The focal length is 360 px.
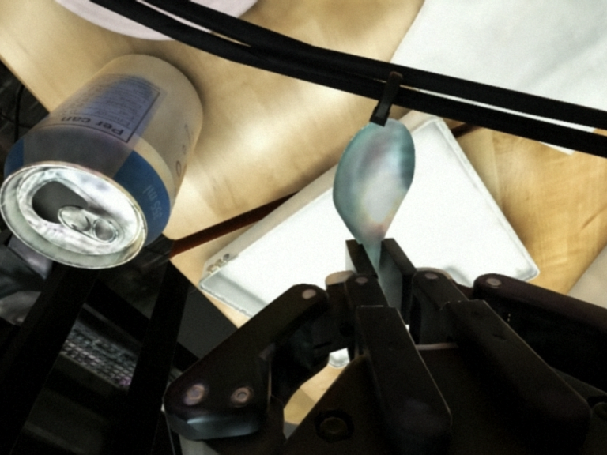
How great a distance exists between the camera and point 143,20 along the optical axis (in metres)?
0.09

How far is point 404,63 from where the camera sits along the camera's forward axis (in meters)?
0.23

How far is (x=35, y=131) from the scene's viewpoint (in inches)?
5.37

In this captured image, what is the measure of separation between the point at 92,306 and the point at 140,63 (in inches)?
28.27

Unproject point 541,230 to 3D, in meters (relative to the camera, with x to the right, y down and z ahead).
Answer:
(0.216, 0.003, 0.334)

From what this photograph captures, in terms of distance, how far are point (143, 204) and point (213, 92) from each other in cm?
11.8

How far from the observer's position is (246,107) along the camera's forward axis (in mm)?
244

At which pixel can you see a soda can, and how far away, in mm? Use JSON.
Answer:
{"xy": [88, 174], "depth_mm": 136}

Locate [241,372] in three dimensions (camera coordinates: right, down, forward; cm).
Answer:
(-1.4, 3.4, 8.4)

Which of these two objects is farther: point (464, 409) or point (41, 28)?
point (41, 28)

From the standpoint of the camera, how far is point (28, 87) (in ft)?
0.74

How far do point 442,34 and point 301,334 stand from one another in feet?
0.67

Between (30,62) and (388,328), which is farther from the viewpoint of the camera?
(30,62)

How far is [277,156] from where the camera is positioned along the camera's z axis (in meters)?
0.27

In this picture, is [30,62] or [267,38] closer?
[267,38]

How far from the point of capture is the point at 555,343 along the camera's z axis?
0.11 metres

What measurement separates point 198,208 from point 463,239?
0.769ft

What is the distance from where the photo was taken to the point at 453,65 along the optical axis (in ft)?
0.76
